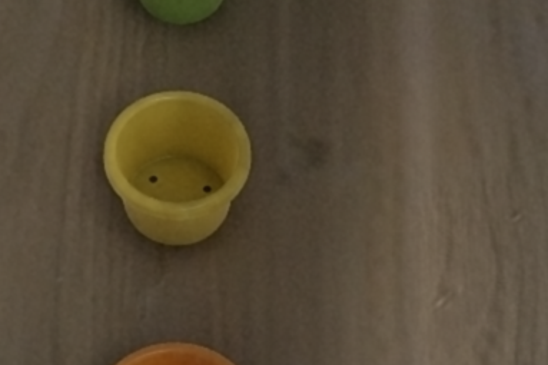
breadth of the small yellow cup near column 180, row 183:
5 centimeters
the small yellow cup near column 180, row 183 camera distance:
72 centimeters
